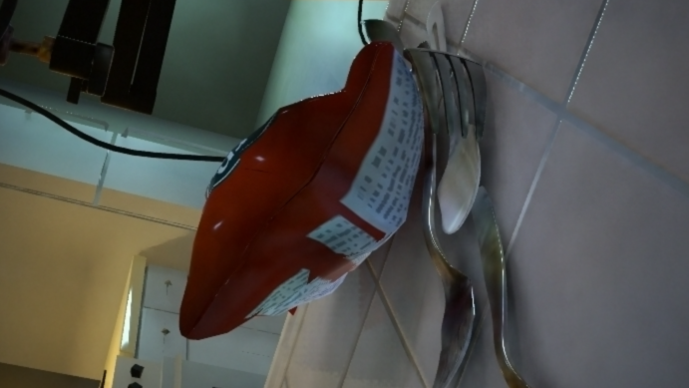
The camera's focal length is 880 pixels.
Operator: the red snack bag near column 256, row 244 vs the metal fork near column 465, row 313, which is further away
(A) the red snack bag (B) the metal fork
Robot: A
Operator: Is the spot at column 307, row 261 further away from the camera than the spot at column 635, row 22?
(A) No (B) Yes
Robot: B
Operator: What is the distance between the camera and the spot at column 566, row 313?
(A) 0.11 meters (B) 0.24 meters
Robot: B
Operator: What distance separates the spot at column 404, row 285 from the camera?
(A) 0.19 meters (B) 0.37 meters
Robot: B
